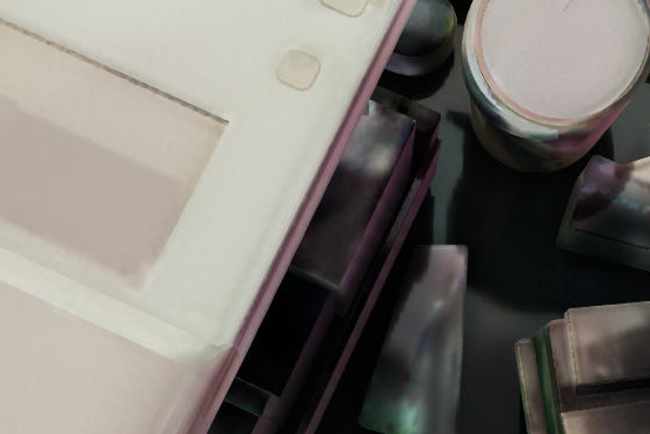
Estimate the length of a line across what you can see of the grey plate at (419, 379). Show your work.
Physical size: about 2.6 cm
Opposite edges: (383, 344), (463, 348)
Apparent size = sqrt((463 - 383)^2 + (348 - 344)^2) = 80 px
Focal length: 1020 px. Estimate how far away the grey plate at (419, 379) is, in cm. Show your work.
Depth = focal length * physical size / apparent size = 1020 * 2.6 / 80 = 33.1 cm
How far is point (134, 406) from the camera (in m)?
0.183
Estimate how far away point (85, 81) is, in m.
0.201
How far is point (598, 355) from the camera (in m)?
0.265
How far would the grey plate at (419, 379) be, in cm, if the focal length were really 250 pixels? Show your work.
Depth = focal length * physical size / apparent size = 250 * 2.6 / 80 = 8.1 cm
